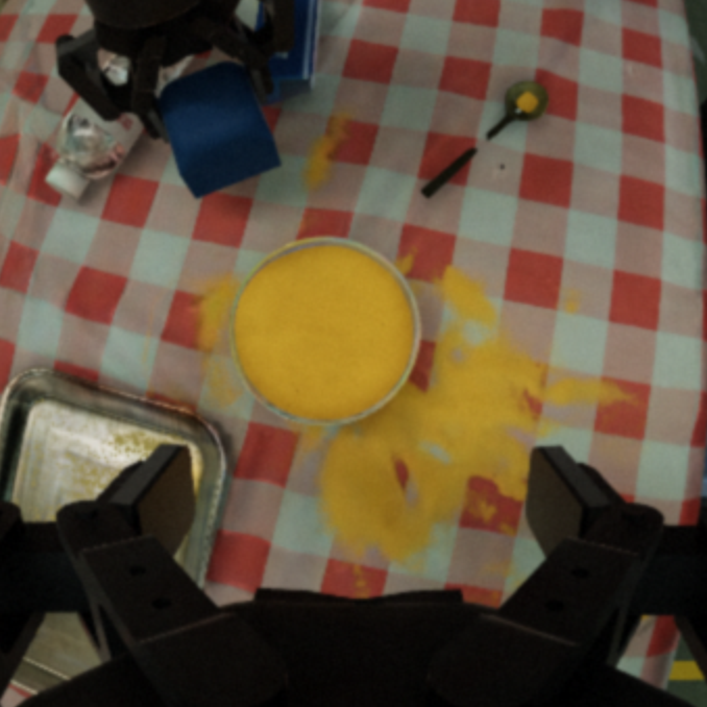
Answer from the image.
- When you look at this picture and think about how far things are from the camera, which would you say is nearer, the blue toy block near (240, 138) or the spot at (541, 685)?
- Pretty sure it's the spot at (541, 685).
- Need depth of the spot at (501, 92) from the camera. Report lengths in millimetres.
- I'd say 421 millimetres.
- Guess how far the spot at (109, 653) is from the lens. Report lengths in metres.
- The spot at (109, 653) sits about 0.080 metres away.
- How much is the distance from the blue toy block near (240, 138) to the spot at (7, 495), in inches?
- ~12.3 inches
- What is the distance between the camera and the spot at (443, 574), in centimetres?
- Around 36.9 centimetres.
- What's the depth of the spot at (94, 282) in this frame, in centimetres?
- Estimated at 40.5 centimetres.
